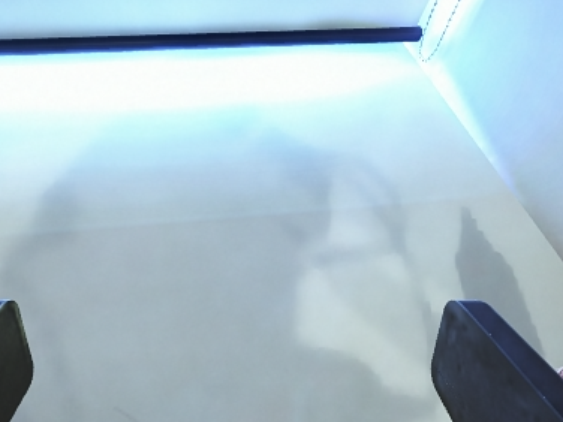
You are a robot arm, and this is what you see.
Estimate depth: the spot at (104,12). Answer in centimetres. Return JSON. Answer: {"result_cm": 32.5}
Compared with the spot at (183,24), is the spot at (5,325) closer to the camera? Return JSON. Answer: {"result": true}
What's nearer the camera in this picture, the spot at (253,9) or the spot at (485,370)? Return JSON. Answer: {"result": "spot at (485,370)"}
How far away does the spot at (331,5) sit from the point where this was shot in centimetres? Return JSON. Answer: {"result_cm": 37.4}
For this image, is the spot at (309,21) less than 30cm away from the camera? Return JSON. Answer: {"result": false}
